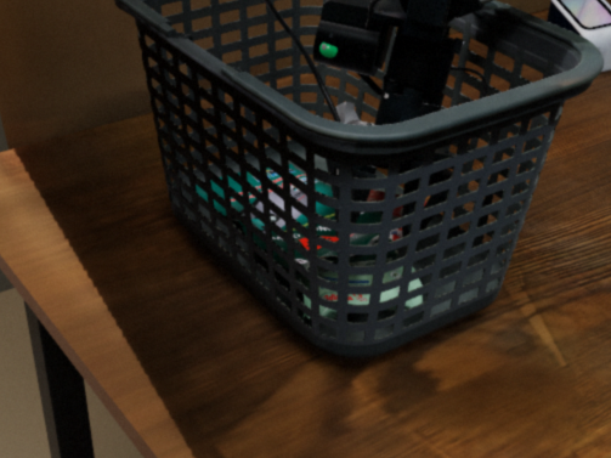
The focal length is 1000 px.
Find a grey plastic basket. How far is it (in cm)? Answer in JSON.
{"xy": [565, 55], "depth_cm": 88.3}
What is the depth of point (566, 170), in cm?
125.4
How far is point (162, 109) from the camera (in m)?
1.080
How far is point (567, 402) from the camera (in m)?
0.909
